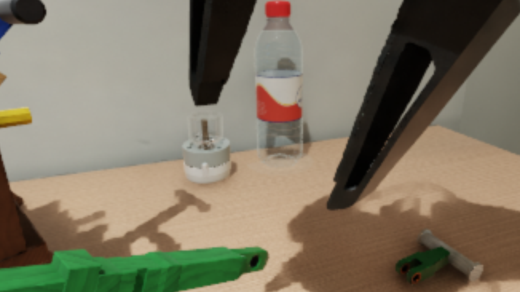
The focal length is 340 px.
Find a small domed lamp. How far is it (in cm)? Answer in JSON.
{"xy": [206, 163], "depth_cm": 39.7}
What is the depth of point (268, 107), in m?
0.42
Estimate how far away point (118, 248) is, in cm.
29.8
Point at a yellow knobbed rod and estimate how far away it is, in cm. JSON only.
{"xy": [0, 115], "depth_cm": 24.0}
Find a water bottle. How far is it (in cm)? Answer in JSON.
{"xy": [283, 98], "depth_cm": 41.8}
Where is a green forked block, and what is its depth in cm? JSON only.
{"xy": [436, 259], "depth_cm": 26.2}
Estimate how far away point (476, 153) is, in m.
0.49
